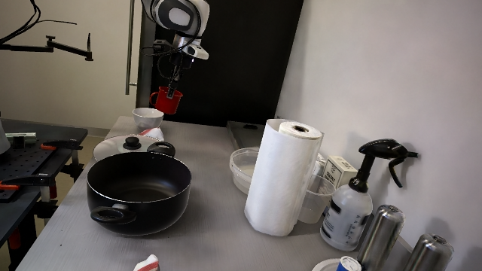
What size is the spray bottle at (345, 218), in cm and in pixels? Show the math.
Actual size ≈ 16.2 cm
Edge pixels: (334, 247), (356, 191)
Size in the image = √((356 - 334)² + (247 - 191)²) = 60 px
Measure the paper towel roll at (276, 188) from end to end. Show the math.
Actual size ≈ 30.2 cm
Edge pixels: (263, 233), (297, 122)
Size in the image = √((297 - 263)² + (233 - 122)²) = 116 px
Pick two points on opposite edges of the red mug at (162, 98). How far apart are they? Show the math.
Actual size ≈ 10.1 cm
Edge pixels: (151, 94), (177, 104)
Size in the image = √((177 - 151)² + (104 - 94)²) = 28 px
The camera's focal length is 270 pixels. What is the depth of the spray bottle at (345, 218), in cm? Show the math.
Distance from the camera = focal length × actual size / size in the image = 270 × 16.2 / 60 = 72.9 cm
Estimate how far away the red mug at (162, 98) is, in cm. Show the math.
Distance from the camera = focal length × actual size / size in the image = 270 × 10.1 / 28 = 97.4 cm
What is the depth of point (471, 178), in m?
0.512
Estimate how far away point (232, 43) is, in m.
1.344
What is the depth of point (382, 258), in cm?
53.2
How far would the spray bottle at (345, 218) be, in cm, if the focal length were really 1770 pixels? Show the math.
Distance from the camera = focal length × actual size / size in the image = 1770 × 16.2 / 60 = 477.9 cm
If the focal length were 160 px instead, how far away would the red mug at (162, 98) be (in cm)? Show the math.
Distance from the camera = focal length × actual size / size in the image = 160 × 10.1 / 28 = 57.7 cm
